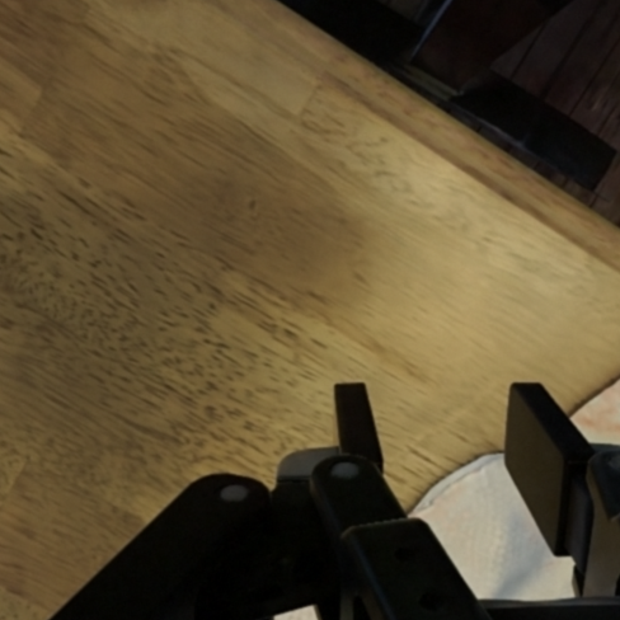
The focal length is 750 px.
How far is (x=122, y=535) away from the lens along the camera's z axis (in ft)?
1.184

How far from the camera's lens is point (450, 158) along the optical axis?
1.096ft

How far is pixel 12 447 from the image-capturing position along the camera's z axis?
0.355 metres

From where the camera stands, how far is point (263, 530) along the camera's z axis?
11.6 cm

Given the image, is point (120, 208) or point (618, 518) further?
point (120, 208)

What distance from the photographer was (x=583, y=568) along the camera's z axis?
0.128m

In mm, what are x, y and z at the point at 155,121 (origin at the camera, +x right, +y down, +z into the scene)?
(-67, -82, 332)

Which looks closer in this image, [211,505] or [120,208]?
[211,505]

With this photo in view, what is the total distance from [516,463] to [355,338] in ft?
0.611

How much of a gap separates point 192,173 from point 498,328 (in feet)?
0.513

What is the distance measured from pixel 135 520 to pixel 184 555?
27.5 cm

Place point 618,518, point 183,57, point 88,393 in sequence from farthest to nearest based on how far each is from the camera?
point 88,393 > point 183,57 > point 618,518

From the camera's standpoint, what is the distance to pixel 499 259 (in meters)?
0.339

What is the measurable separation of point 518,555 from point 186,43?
0.925 feet

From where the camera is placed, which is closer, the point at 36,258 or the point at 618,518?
the point at 618,518

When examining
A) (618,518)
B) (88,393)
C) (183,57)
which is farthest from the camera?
(88,393)

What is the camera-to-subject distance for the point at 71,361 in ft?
1.143

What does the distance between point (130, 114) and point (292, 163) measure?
73mm

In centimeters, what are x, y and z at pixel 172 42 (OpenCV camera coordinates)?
(-5.9, -11.5, 32.7)

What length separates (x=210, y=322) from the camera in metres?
0.345

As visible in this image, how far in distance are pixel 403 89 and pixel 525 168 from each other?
0.218 feet

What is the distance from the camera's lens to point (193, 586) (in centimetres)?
10.0

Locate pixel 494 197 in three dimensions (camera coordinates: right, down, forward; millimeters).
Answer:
(84, -51, 335)
